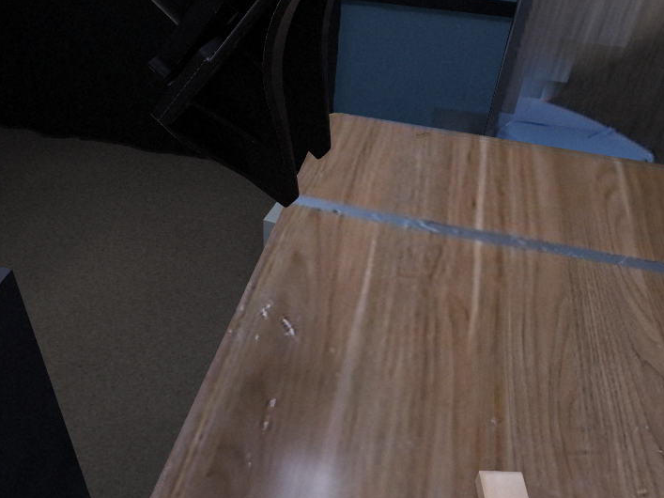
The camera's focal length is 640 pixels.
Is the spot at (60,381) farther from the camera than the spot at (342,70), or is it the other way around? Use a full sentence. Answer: From the camera's viewpoint, the farther of the spot at (60,381) and the spot at (342,70) is the spot at (342,70).
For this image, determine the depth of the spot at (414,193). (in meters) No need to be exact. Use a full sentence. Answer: The spot at (414,193) has a depth from the camera of 0.8 m.
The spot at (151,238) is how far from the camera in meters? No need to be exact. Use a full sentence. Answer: In this image, the depth of the spot at (151,238) is roughly 2.0 m.
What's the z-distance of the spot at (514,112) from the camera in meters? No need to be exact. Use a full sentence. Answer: The distance between the lens and the spot at (514,112) is 2.0 m.
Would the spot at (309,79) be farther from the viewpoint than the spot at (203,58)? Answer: yep
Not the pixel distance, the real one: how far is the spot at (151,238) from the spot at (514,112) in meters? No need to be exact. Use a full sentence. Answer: The vector from the spot at (151,238) to the spot at (514,112) has a length of 1.2 m.
